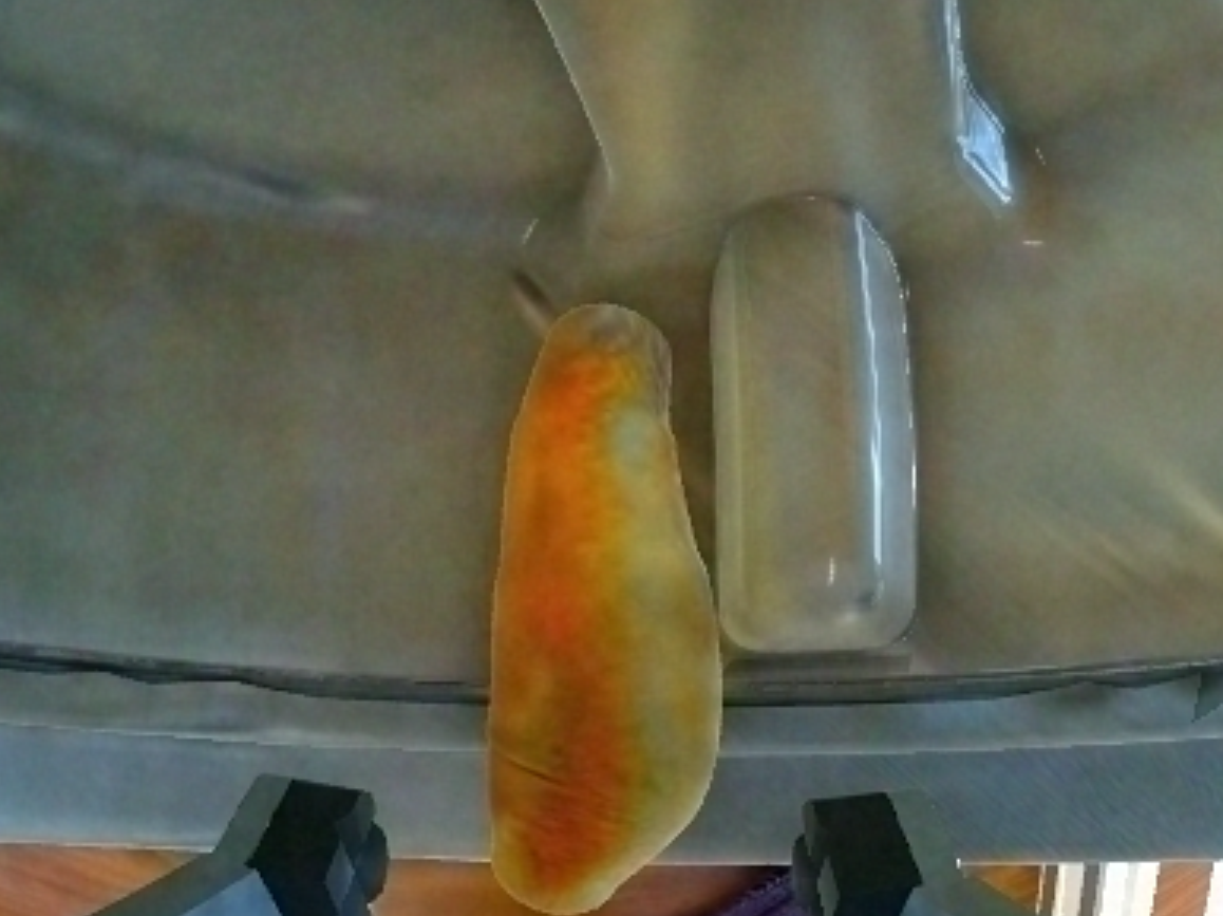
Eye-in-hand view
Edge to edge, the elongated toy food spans 2.9 cm.
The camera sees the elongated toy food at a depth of 8.6 cm.
